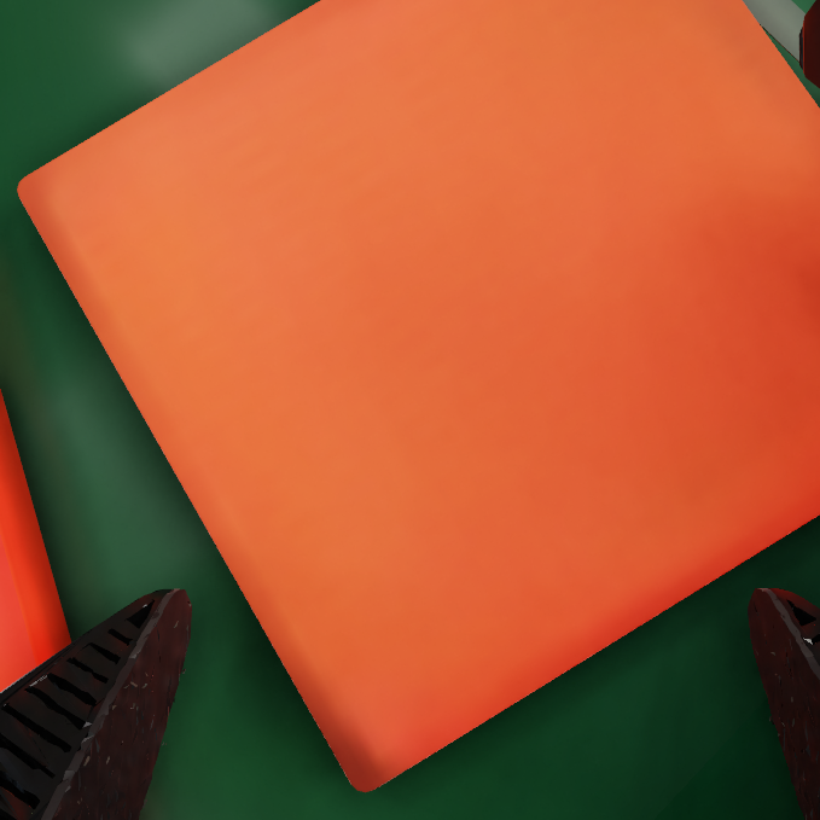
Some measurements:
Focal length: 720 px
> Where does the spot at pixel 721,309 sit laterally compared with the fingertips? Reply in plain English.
0.046 metres to the right, more or less.
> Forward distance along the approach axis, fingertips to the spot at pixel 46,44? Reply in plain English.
The spot at pixel 46,44: 0.071 metres.
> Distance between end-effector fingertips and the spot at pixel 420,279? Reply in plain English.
It's 0.044 metres.
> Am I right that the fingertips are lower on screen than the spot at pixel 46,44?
Yes.
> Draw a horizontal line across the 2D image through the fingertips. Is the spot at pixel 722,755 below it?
Yes.
